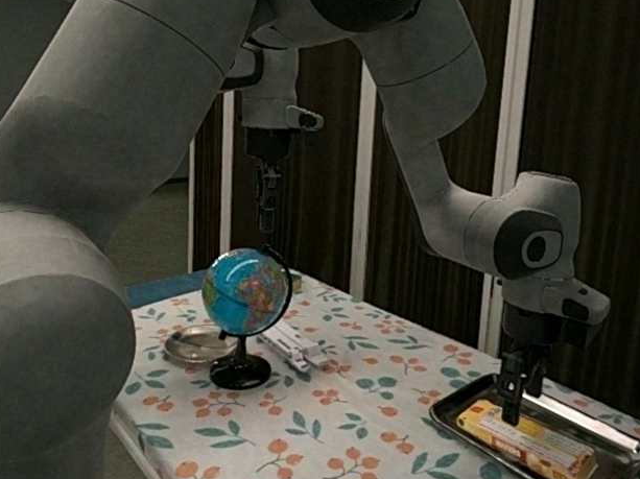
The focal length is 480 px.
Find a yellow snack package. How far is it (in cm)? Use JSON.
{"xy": [563, 465], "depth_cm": 62.7}
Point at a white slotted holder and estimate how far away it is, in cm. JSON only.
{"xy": [283, 335], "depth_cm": 95.7}
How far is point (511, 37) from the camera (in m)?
1.030
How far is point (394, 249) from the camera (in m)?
1.427
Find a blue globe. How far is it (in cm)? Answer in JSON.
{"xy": [251, 295], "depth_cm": 76.4}
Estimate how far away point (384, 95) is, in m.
0.498
